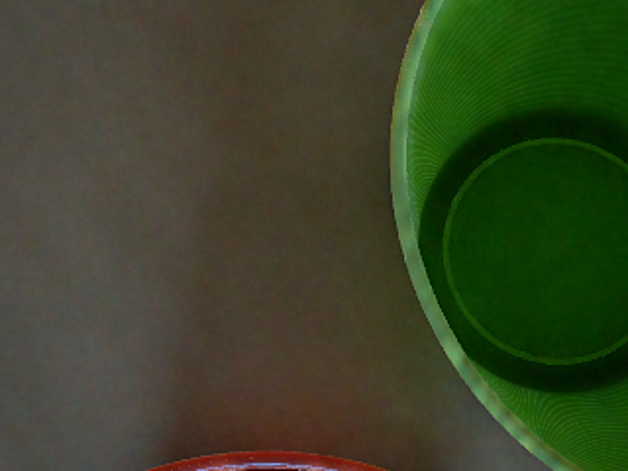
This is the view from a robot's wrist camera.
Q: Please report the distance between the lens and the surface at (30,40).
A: About 17.4cm
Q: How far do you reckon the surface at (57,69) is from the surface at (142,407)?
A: About 6.8cm
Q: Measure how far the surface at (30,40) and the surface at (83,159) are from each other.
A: About 2.6cm
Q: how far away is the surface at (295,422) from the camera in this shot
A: About 16.3cm
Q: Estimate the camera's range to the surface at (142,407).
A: About 16.4cm
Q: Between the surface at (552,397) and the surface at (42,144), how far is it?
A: About 10.8cm
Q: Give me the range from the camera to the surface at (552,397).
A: About 15.4cm
